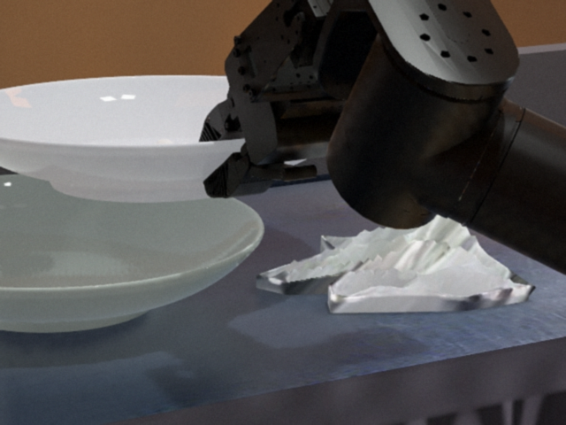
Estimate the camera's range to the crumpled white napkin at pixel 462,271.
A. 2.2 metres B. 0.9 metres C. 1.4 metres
C

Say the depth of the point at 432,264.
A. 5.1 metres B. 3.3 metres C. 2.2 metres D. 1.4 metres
D

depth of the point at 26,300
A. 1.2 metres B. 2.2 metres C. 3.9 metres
A

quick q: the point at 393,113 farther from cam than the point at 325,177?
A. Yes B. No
B

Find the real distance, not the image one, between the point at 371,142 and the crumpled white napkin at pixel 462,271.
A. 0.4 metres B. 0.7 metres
A

